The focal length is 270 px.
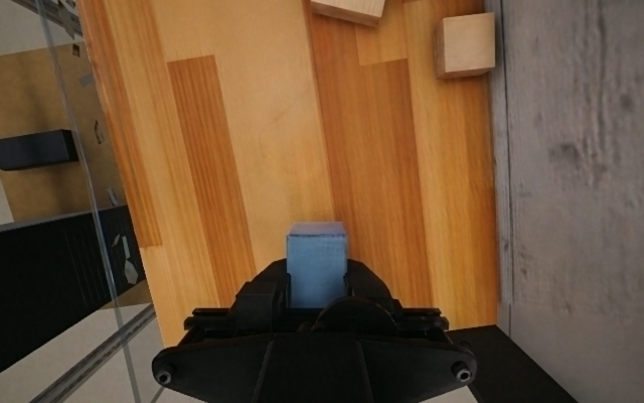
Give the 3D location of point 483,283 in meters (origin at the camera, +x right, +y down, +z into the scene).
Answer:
(0.114, 0.058, 0.190)

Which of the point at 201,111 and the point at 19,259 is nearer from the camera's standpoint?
the point at 201,111

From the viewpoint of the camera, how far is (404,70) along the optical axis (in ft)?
0.558

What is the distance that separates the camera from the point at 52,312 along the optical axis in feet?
1.227

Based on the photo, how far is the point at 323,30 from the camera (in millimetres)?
167

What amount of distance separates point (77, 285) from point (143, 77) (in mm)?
416

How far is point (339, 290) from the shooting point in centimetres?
12.7

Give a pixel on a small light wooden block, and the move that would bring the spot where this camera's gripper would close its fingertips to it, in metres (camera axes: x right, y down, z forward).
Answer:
(470, 36), offset (0.087, -0.137, 0.005)

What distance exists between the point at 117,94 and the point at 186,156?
5.8cm

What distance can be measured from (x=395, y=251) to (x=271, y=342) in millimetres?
125

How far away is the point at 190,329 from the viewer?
0.099 m

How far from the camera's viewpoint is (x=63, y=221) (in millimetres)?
409

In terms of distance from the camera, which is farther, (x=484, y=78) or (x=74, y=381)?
(x=74, y=381)

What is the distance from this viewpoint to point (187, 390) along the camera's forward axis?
0.085m

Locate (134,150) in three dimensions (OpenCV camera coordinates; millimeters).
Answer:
(-125, -34, 178)

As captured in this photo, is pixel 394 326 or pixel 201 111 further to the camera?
pixel 201 111

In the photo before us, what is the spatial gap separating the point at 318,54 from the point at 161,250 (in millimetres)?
169

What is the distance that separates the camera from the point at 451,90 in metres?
0.172
